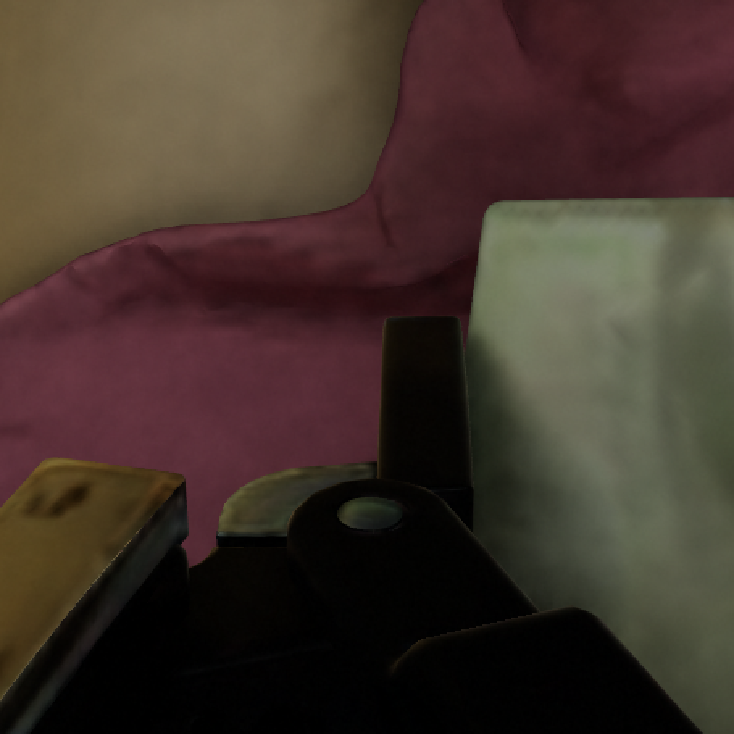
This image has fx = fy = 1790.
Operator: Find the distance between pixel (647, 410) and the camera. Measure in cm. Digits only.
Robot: 17.0
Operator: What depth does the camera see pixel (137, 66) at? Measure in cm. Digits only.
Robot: 25.0
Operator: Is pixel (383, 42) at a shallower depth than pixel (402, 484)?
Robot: no
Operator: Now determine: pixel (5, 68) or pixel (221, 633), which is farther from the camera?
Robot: pixel (5, 68)
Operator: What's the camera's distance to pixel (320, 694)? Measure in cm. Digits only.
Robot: 12.4
